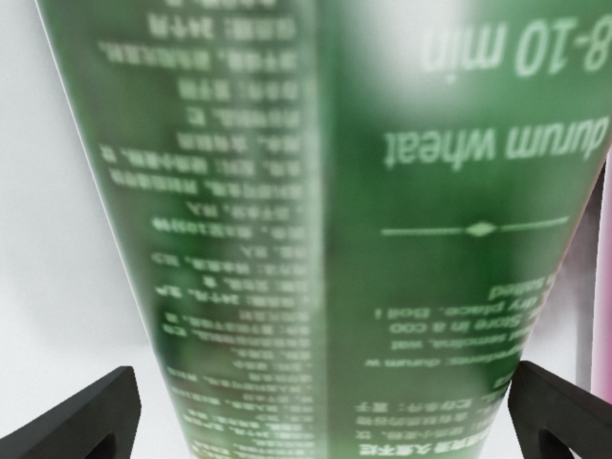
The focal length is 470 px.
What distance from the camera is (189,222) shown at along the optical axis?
7.7 cm

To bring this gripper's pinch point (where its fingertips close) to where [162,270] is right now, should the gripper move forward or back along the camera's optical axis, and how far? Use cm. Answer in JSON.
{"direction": "back", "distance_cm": 2.7}

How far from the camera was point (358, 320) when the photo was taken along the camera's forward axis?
87 millimetres

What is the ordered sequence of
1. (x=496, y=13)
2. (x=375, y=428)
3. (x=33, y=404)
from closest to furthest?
1. (x=496, y=13)
2. (x=375, y=428)
3. (x=33, y=404)

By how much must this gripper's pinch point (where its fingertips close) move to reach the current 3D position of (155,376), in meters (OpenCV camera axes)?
(-0.049, 0.006, 0.025)

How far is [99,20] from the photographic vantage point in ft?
0.197

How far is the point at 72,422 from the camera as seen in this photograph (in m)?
0.082

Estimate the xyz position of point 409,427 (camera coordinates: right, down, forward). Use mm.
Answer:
(24, 45, 107)

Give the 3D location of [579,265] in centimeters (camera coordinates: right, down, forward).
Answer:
(6.6, 0.9, 11.2)

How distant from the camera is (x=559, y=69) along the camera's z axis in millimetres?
59

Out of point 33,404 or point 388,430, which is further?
point 33,404

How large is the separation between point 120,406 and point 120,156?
6.0cm

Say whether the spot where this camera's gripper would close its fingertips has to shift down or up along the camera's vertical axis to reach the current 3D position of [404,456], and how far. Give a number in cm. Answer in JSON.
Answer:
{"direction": "down", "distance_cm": 1.9}

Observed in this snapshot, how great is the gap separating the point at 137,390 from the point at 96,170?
0.060 metres

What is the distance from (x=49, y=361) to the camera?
13.3 centimetres

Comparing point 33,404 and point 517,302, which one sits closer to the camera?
point 517,302

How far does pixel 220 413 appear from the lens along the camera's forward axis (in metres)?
0.111

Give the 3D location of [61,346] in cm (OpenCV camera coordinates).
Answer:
(-6.8, 3.2, 12.9)

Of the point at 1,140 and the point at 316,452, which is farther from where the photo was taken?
the point at 316,452

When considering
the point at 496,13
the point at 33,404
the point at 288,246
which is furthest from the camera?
the point at 33,404

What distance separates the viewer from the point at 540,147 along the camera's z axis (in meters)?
0.065

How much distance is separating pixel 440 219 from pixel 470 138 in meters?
0.014

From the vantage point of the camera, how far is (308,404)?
0.104 metres

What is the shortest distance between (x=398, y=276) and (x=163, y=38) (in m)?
0.051

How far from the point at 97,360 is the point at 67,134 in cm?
7.1

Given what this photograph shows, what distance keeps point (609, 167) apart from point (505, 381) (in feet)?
0.161

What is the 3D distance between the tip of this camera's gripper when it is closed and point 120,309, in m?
0.055
